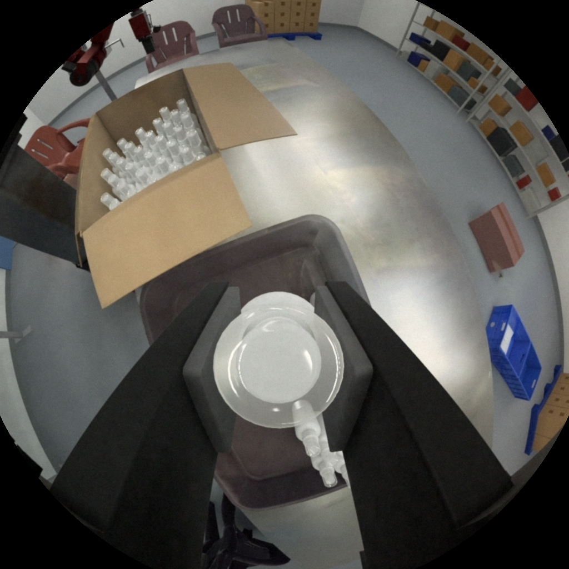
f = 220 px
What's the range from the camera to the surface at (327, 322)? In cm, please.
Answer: It's 4.6 centimeters away.
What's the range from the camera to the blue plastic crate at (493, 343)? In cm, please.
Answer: It's 108.0 centimeters away.
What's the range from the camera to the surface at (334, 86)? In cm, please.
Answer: It's 52.7 centimeters away.
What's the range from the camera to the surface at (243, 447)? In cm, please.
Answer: It's 35.7 centimeters away.
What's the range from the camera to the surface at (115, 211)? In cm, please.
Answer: It's 21.3 centimeters away.
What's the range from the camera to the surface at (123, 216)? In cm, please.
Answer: It's 21.4 centimeters away.
